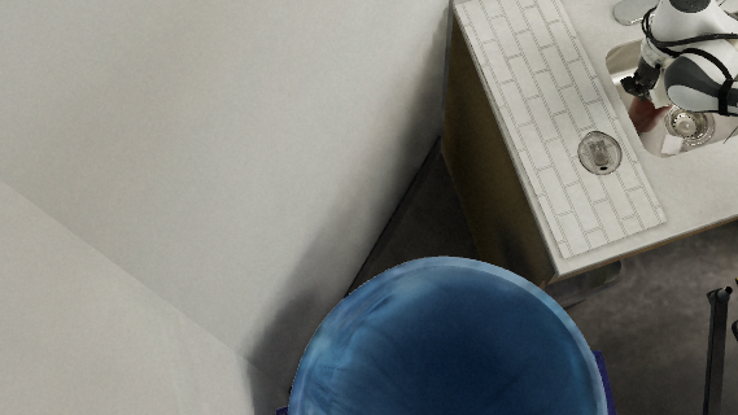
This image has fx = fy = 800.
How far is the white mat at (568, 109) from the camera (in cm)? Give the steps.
True size ≈ 22.0 cm
Edges: (509, 135), (605, 94)
Size in the image = √((605 - 509)² + (135 - 94)²) = 104 px
Distance from the camera = focal length · true size / size in the image = 800 · 22.0 / 104 = 169.2 cm
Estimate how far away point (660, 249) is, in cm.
244.5
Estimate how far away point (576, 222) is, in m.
1.525
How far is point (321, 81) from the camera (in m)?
1.208
